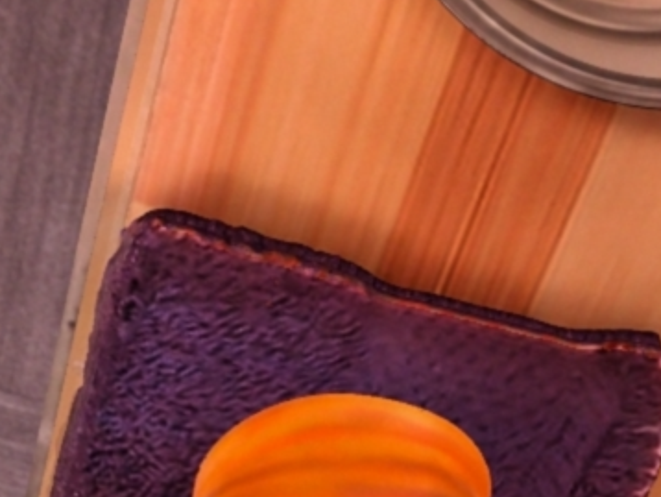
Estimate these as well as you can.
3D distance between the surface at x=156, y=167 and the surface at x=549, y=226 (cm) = 7.4
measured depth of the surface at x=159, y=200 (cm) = 20.5
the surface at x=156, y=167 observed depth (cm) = 20.2
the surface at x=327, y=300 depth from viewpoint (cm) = 19.8
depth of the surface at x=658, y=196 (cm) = 19.7
